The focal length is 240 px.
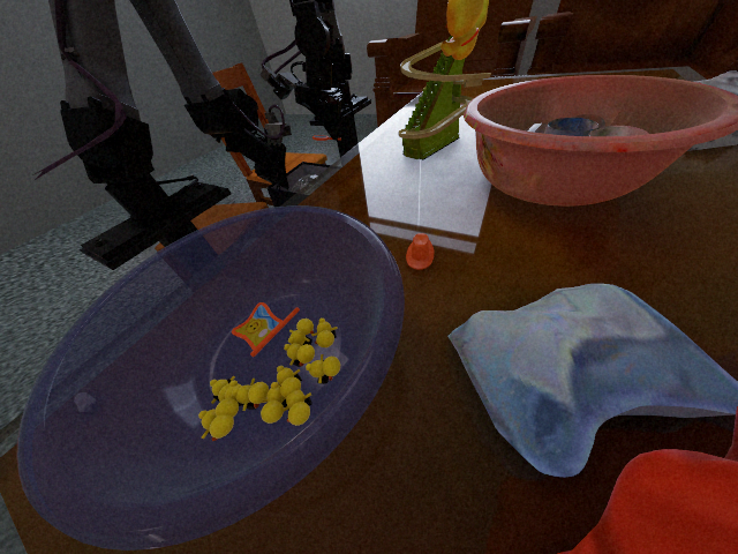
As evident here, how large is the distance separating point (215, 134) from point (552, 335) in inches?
28.43

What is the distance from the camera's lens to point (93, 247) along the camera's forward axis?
1.183 ft

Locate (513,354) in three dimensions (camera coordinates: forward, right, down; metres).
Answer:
(0.156, 0.095, 0.051)

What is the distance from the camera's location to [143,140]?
354 millimetres

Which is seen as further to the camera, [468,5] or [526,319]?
[468,5]

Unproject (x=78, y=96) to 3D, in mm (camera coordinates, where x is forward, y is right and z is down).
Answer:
(315, -382, -238)

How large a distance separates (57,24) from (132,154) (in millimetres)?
145

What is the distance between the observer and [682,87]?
0.913 feet

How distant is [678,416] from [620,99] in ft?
1.33

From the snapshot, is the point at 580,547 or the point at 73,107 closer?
the point at 580,547

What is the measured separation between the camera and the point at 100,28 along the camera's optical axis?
1.035 ft

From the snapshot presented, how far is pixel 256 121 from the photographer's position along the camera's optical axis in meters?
0.60

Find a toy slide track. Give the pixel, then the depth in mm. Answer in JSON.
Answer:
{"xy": [435, 112], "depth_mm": 427}

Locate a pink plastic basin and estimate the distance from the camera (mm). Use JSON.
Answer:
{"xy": [582, 164], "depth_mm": 236}

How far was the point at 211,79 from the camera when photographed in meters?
0.47

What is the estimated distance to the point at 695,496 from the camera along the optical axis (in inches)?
2.71

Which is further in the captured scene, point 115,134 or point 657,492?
point 115,134

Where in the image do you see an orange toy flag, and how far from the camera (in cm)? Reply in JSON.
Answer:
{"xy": [249, 331], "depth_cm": 23.4}

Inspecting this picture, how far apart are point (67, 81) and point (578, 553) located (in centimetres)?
63.4

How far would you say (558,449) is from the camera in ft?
0.44
